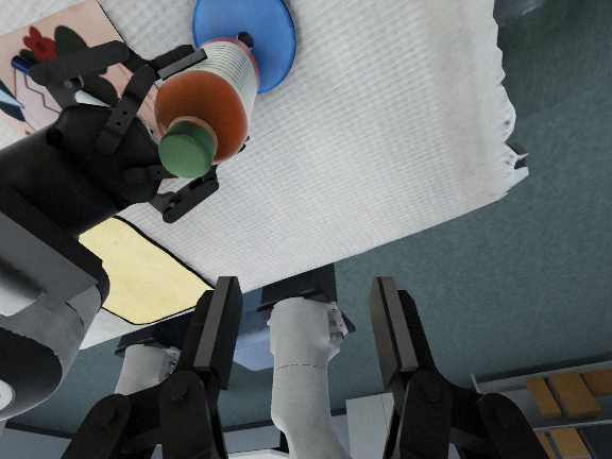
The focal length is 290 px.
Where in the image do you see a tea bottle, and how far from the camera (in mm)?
(224, 84), 196 mm

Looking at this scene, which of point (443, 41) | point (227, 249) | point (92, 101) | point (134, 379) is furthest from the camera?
point (134, 379)

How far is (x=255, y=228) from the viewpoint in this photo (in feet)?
1.654

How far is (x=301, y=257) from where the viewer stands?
559 mm

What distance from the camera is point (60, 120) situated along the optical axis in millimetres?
197

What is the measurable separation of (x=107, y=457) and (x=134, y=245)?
525mm

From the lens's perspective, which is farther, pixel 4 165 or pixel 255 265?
pixel 255 265

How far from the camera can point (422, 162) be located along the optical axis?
413 mm

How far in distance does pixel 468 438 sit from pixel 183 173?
0.181 metres

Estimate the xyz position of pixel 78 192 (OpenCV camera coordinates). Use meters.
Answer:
(-0.155, -0.025, 0.198)

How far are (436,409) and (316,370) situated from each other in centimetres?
52.8

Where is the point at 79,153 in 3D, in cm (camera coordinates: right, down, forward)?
(-16.3, -5.5, 20.9)

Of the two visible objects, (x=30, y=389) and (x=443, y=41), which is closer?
(x=30, y=389)

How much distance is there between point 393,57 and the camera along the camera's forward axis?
32.0 cm

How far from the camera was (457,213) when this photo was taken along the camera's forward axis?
48.2 centimetres

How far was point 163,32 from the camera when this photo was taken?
303 millimetres

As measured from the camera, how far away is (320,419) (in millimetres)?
498

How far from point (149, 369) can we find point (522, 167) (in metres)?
0.939
